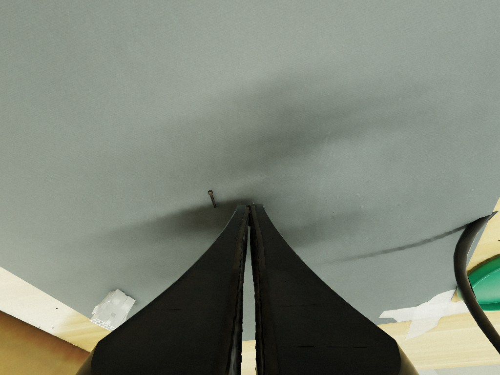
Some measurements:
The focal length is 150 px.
Operator: Horizontal and vertical move so the jaws point at the white connector?
Robot: Go 13 cm to the left and 12 cm down.
